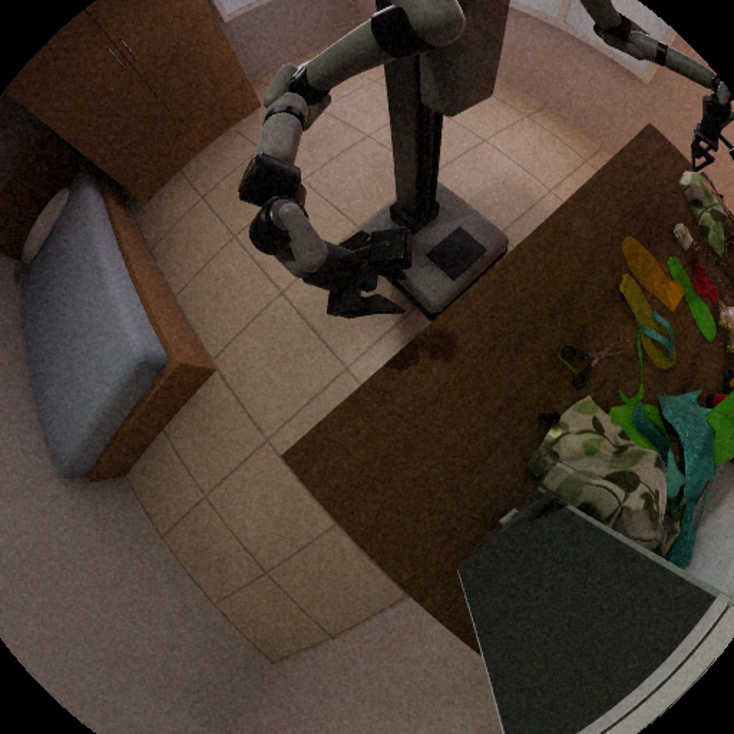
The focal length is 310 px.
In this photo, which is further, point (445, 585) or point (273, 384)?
point (273, 384)

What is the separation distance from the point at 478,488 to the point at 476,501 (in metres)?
0.02

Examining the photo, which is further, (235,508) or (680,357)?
(235,508)

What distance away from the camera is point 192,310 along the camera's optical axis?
1.45m

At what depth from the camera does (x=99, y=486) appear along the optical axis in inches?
46.54

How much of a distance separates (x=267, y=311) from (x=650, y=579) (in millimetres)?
1492

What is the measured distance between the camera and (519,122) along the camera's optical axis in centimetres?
137.3

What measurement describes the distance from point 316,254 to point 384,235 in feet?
0.25

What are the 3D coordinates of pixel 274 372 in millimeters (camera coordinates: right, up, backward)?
(-407, -22, -1345)

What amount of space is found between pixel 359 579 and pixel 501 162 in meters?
2.20

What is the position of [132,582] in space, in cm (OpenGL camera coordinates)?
(-111.7, -102.8, -94.7)

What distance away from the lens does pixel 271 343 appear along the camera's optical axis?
1.36 meters

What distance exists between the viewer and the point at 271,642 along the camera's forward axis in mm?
1170

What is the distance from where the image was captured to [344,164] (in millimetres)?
1452

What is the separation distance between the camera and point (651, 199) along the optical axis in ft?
1.63

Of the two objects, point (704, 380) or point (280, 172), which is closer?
point (280, 172)

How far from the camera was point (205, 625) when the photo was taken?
1.08 m
